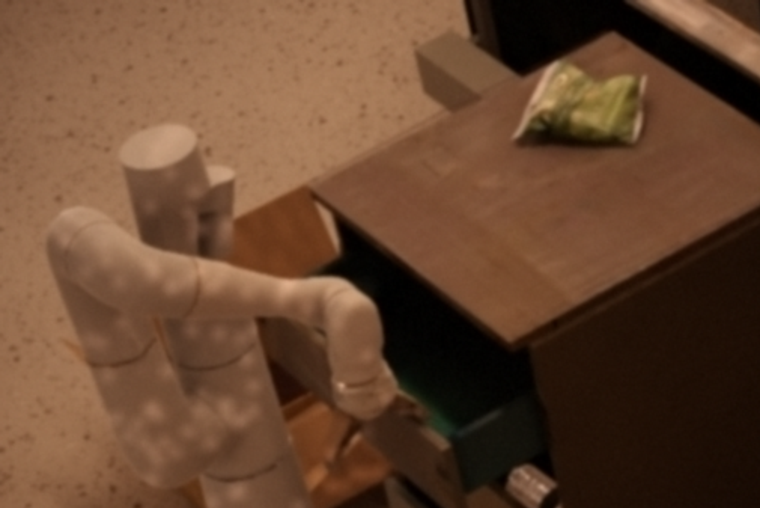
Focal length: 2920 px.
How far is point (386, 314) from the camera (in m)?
4.936
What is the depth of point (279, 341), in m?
4.868
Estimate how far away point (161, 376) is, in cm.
435.7
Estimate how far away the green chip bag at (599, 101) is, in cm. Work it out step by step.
Real size ≈ 19.4 cm
Endpoints: (531, 100), (642, 103)
Apparent size = √((642 − 531)² + (103 − 100)²) = 111 px
Distance from the camera = focal length × real size / apparent size = 2920 × 19.4 / 111 = 510.3 cm
